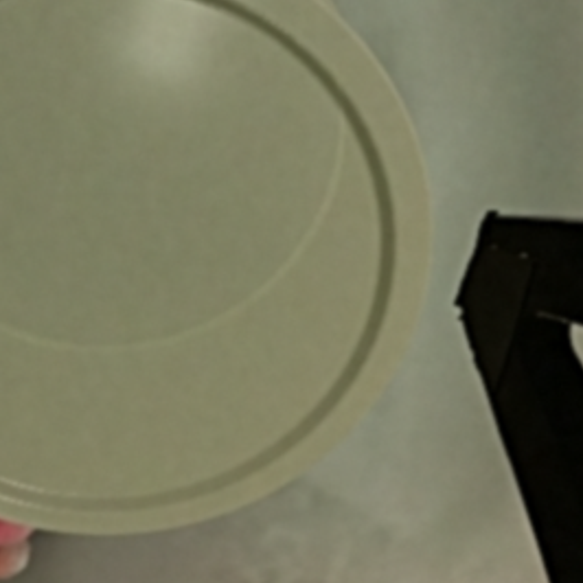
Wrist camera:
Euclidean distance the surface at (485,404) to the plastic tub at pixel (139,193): 6 inches
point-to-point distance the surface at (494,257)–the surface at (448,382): 4 inches
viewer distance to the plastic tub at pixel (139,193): 3 inches
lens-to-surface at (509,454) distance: 3 inches
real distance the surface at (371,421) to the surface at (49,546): 4 inches
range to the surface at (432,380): 7 inches
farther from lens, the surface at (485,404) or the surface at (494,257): The surface at (485,404)
